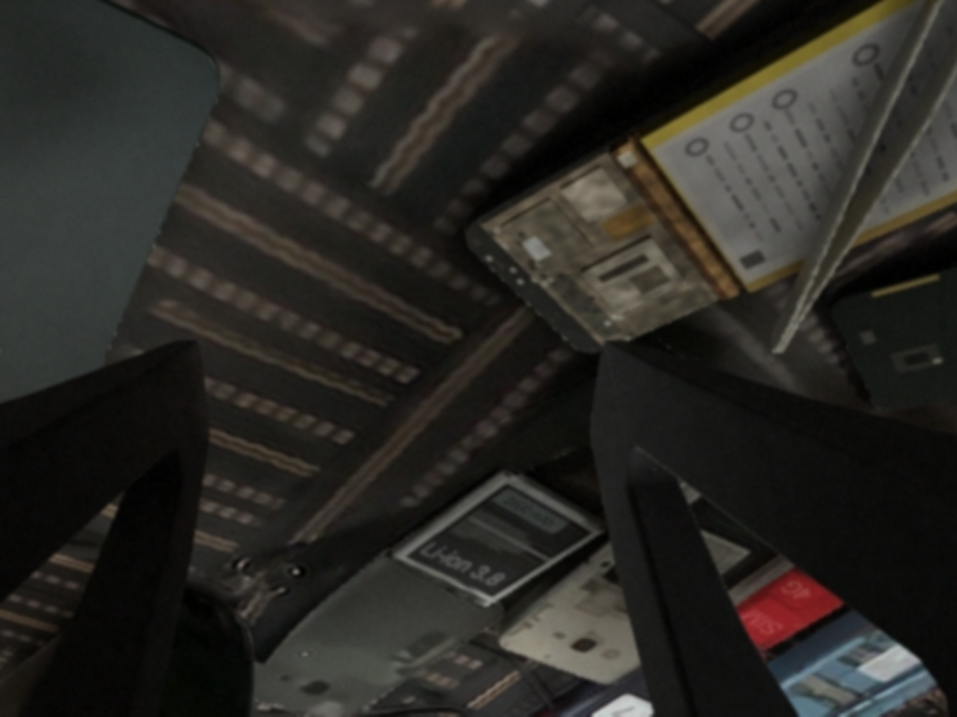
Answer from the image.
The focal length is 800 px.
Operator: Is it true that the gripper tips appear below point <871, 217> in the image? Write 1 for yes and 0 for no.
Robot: 1.
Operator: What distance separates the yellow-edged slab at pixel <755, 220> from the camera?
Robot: About 0.195 m.
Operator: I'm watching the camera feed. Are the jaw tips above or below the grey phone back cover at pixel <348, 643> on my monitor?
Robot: In the photo, the jaw tips are above the grey phone back cover at pixel <348, 643>.
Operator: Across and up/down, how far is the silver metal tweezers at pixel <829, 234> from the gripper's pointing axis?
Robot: It's 0.102 m right and 0.016 m down.
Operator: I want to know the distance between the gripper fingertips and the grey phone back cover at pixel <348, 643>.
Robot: I'd put it at 0.272 m.
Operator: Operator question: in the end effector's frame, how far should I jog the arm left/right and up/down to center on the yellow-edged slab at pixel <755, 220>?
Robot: Go 0.089 m right and 0.016 m down.
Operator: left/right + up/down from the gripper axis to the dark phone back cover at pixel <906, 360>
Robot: Go 0.160 m right and 0.073 m down.
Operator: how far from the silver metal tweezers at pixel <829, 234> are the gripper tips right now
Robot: I'd put it at 0.135 m.
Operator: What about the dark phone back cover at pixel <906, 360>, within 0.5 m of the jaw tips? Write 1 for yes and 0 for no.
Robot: 1
